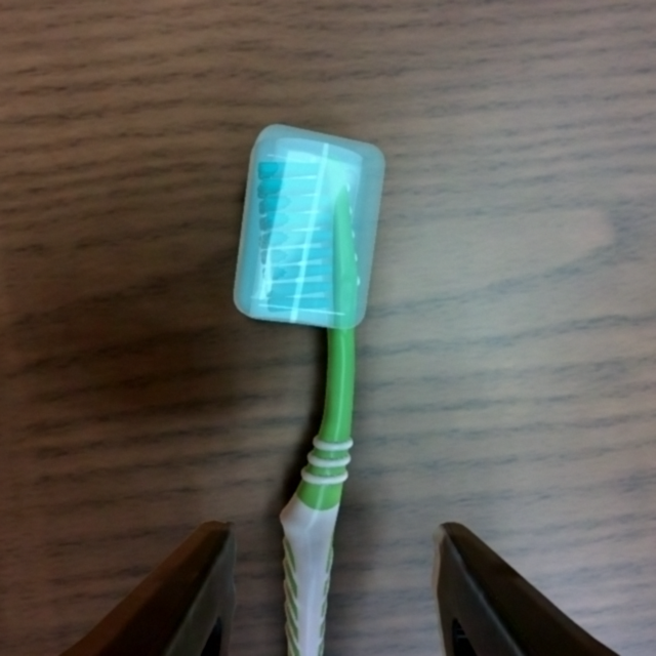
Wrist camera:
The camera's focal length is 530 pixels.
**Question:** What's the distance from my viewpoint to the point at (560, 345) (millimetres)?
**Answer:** 120 millimetres.

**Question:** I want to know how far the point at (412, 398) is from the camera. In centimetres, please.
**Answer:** 11.9 centimetres.

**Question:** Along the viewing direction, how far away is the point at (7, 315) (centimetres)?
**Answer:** 11.5 centimetres.

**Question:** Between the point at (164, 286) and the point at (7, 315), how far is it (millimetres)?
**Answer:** 34 millimetres.

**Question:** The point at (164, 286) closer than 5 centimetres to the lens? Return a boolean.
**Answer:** False

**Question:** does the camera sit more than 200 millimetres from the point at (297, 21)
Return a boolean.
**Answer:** False

